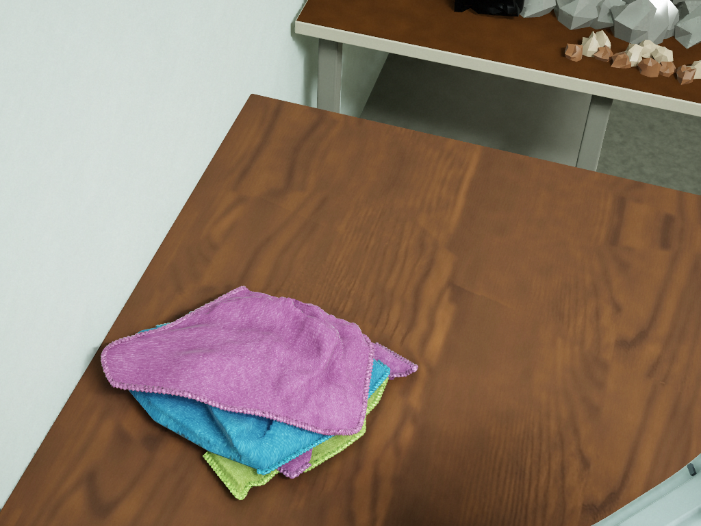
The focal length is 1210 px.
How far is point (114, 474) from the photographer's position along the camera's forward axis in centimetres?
118.6

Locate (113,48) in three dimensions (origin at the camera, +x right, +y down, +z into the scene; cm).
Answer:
(-22.6, -20.5, 115.3)

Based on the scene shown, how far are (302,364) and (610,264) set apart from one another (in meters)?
0.427

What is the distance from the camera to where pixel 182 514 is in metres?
1.158

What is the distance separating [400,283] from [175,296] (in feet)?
0.841

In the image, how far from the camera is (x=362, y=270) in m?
1.395

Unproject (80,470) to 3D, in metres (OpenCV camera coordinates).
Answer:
(-0.266, 0.204, 1.188)

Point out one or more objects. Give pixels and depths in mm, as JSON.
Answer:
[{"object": "purple cloth", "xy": [262, 377], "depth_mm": 1191}]

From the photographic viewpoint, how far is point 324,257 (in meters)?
1.407

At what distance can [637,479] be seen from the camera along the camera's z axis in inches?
47.56

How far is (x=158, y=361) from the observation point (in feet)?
3.969

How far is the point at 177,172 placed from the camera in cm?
141.3

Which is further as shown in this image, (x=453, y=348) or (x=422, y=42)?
(x=422, y=42)

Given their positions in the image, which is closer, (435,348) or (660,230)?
(435,348)

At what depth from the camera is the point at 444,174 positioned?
151.8cm

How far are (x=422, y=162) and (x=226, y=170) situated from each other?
0.813 feet

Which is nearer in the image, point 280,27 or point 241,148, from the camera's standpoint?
point 241,148

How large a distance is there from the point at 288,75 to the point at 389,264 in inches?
19.24
